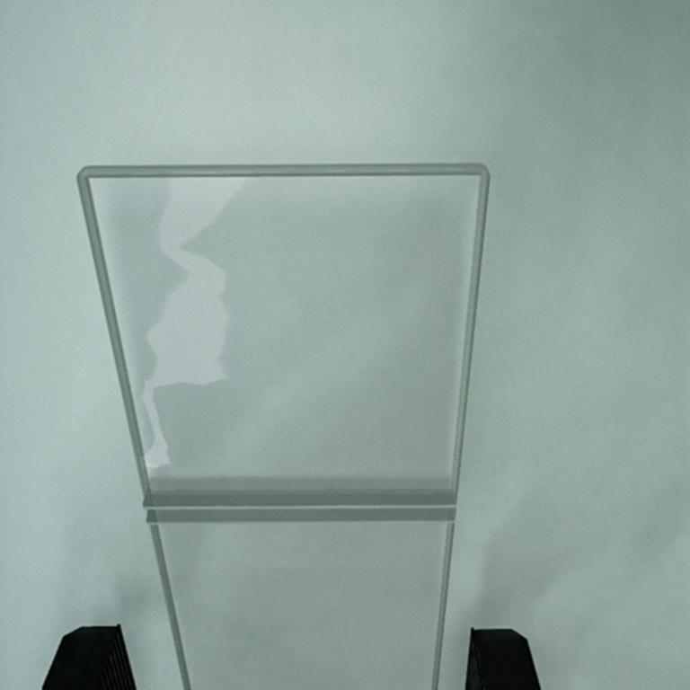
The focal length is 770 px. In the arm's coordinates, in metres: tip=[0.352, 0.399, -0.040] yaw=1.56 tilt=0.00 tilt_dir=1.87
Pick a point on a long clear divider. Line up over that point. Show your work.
Long clear divider: at (322, 370)
Going straight down, the gripper lands at: (301, 610)
Offset right in the image ≈ 0.004 m
Offset up in the image ≈ 0.052 m
Image right, in the arm's axes = (cos(yaw), sin(yaw)) = (cos(1.56), sin(1.56)) = (0.011, 1.000)
Image up, in the arm's axes = (-sin(yaw), cos(yaw)) = (-1.000, 0.011)
Move = offset right × image right + offset up × image up = 0.004 × (0.011, 1.000) + 0.052 × (-1.000, 0.011) = (-0.052, 0.005) m
Goal = tip + move = (0.352, 0.399) + (-0.052, 0.005) = (0.300, 0.404) m
Length of the move = √((-0.052)² + 0.005²) = 0.052 m
Lined up to begin with (within 0.02 m)? 0.052 ≥ 0.02, so no
